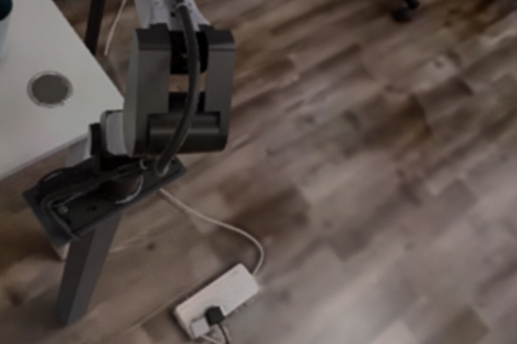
How big is the white power strip at (x=233, y=283) along its longest side? Measure in m.
Answer: 0.23
The white power strip at (x=233, y=283) width? Measure in m.
Answer: 0.09
